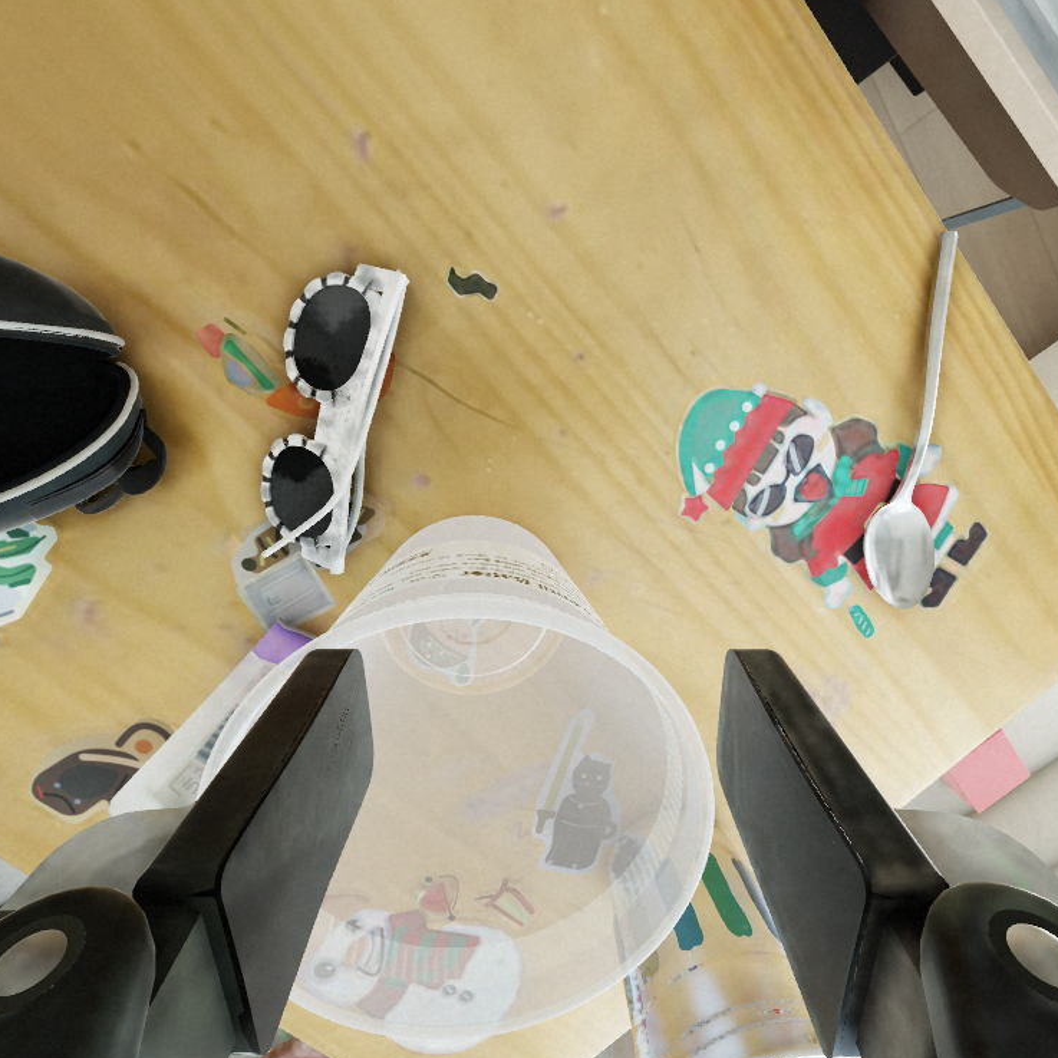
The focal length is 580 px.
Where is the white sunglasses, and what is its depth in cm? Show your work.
Location: (330, 326)
Edges: (297, 542), (353, 277)
Span in the image = sqrt((353 - 297)^2 + (542 - 277)^2) = 271 px
Real span: about 10.1 cm
Depth = focal length * real span / span in the image = 580 * 10.1 / 271 = 21.6 cm
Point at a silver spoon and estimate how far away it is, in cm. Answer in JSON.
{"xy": [903, 562], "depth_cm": 27.6}
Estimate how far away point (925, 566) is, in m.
0.27
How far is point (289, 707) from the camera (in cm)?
6.7
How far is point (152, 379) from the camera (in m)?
0.23
